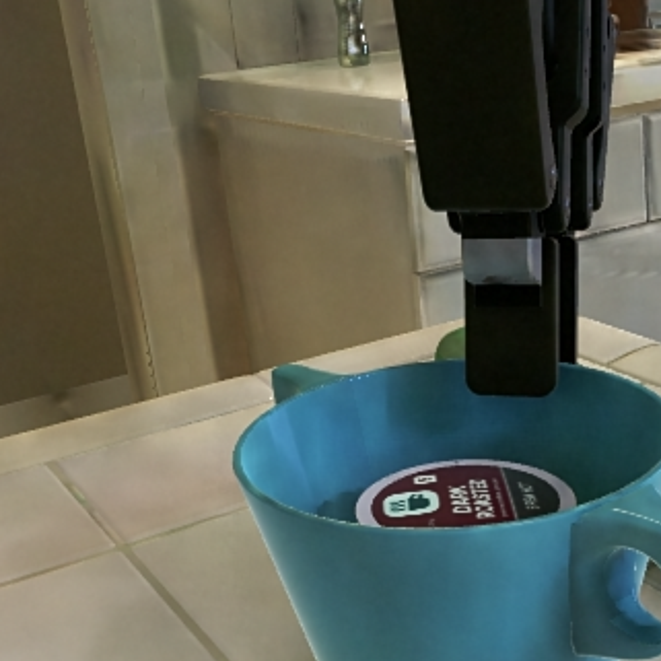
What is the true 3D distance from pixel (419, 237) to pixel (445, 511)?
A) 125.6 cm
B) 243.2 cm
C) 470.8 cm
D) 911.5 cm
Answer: A) 125.6 cm
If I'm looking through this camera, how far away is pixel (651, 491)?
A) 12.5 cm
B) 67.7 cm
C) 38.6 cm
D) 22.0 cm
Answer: D) 22.0 cm
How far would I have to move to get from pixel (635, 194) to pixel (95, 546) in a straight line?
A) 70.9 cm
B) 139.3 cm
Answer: B) 139.3 cm
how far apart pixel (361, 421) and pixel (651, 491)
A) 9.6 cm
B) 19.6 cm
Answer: A) 9.6 cm
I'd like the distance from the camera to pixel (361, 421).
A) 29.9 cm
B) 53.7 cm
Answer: A) 29.9 cm
